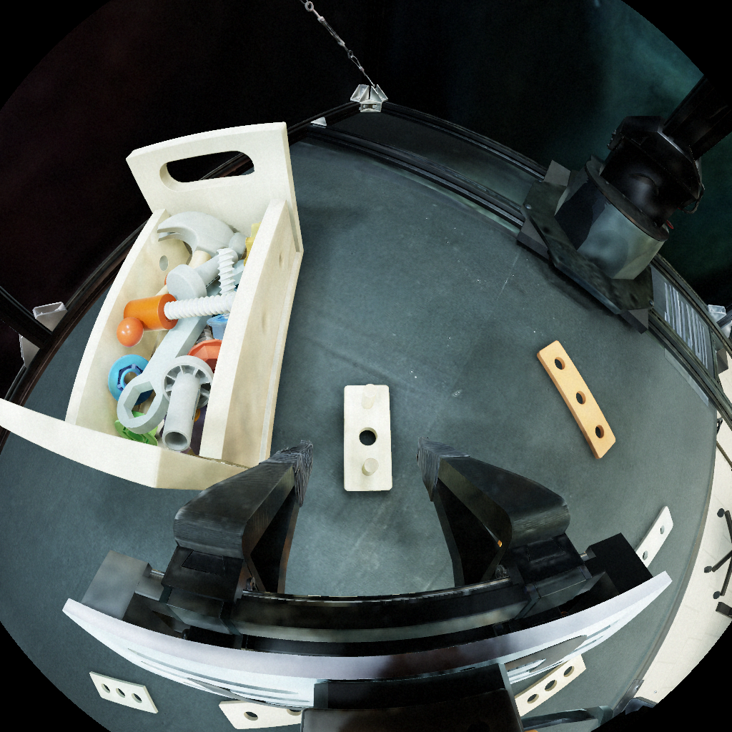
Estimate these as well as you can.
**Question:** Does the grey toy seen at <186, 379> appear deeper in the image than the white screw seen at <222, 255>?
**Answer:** no

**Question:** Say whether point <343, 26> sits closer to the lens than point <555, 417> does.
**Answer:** no

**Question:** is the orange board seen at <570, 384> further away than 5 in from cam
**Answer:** yes

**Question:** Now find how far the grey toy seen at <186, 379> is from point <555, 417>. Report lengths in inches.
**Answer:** approx. 10.4 in

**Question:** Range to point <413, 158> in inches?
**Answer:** approx. 12.4 in

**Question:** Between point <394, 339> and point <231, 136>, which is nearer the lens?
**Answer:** point <231, 136>

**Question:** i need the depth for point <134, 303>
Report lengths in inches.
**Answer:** approx. 6.4 in

